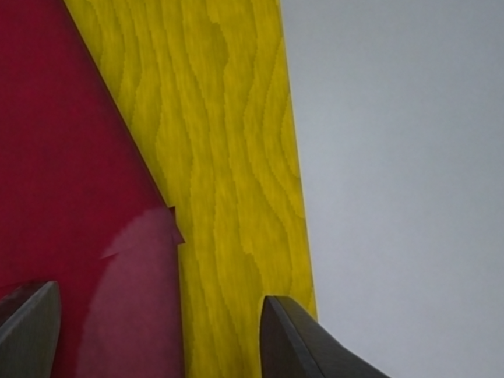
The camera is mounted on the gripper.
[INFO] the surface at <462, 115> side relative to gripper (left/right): right
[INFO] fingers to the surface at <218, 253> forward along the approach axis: 3 cm
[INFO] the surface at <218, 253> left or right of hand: right
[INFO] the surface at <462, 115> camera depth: 28 cm
